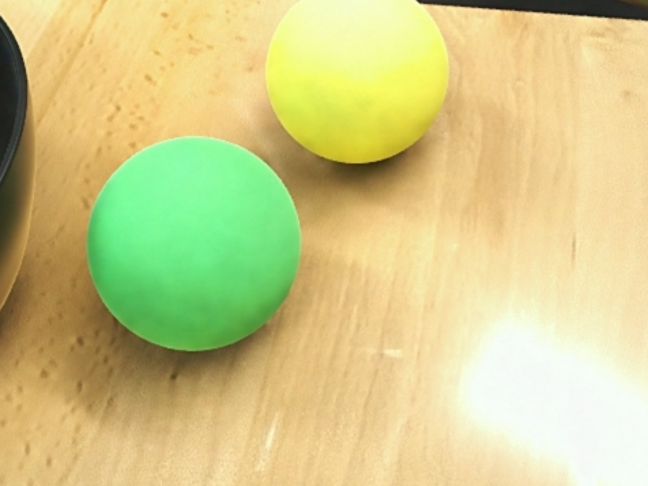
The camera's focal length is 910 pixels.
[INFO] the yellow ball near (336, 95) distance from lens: 27 cm
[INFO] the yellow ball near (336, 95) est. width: 6 cm
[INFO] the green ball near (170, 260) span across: 6 cm
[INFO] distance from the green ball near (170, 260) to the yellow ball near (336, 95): 8 cm
